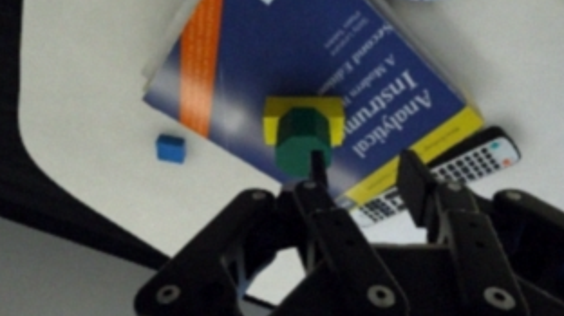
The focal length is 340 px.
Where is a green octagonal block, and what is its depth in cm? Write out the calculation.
Location: (293, 148)
Edge pixels: (303, 106), (303, 176)
Size in the image = 176 − 106 = 70 px
Physical size ≈ 5.1 cm
Distance = focal length × physical size / size in the image = 340 × 5.1 / 70 = 24.8 cm
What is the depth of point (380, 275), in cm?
7.7
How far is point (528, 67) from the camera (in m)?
0.302
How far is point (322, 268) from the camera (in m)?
0.089
